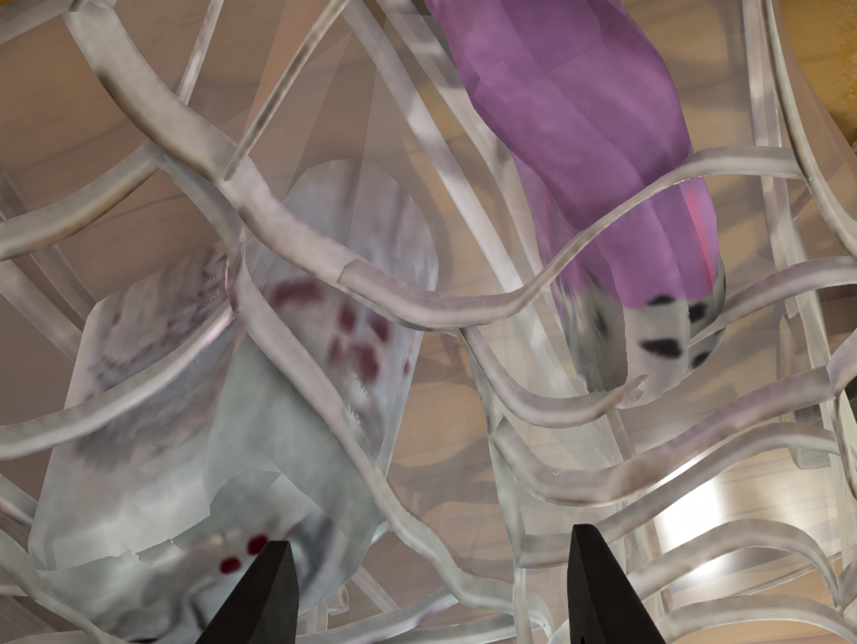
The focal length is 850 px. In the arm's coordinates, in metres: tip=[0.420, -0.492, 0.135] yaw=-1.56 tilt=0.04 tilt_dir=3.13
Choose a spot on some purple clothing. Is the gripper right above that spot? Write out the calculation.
Purple clothing: at (592, 63)
Going straight down, the gripper lands at: (444, 171)
Gap right in the image ~ 0.024 m
Gap up in the image ~ 0.061 m
Image right, in the arm's axes = (cos(yaw), sin(yaw)) = (cos(-1.56), sin(-1.56)) = (0.011, -1.000)
Image up, in the arm's axes = (-sin(yaw), cos(yaw)) = (1.000, 0.011)
Move = gap right * image right + gap up * image up = 0.024 * (0.011, -1.000) + 0.061 * (1.000, 0.011) = (0.061, -0.023) m
Goal = tip + move = (0.420, -0.492) + (0.061, -0.023) = (0.481, -0.515) m
Distance to move = sqrt(0.061**2 + (-0.023)**2) = 0.065 m
Lined up (within 0.02 m)? 0.065 >= 0.02, so no
